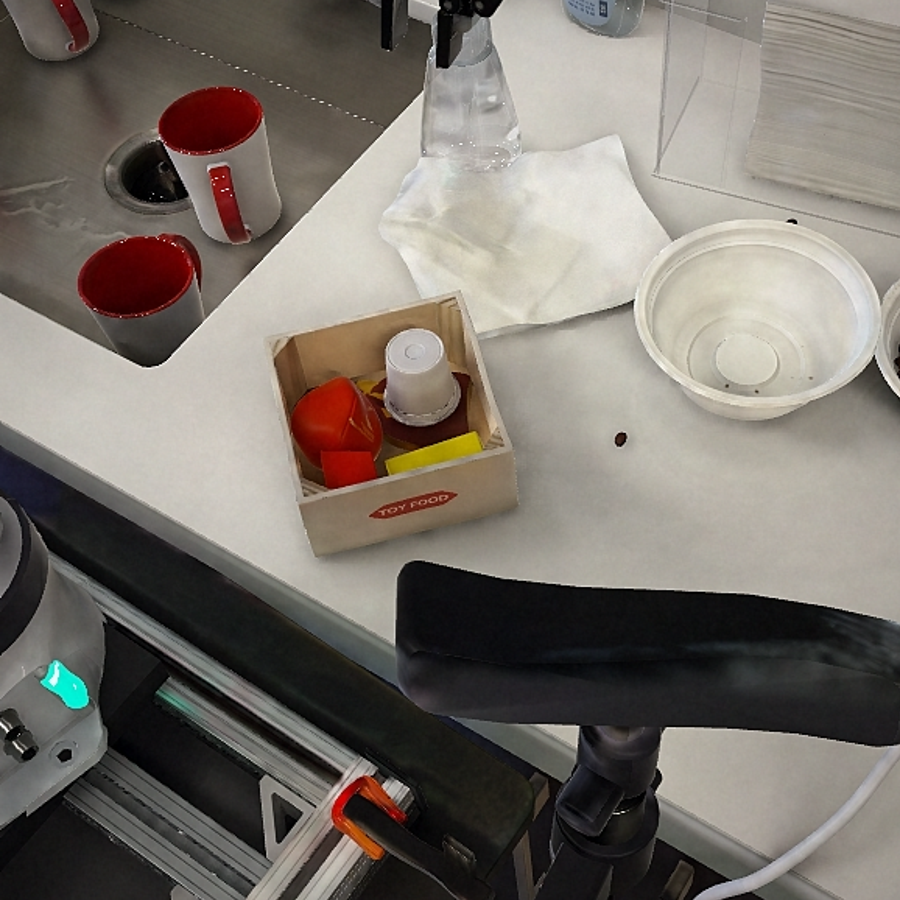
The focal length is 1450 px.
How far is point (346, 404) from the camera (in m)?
0.89
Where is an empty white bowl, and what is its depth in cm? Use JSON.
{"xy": [748, 341], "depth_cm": 96.8}
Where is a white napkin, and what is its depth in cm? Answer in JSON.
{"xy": [551, 256], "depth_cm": 100.9}
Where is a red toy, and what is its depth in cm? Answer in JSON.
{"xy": [358, 424], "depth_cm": 89.4}
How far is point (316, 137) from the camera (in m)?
1.36
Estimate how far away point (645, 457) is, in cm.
92.6
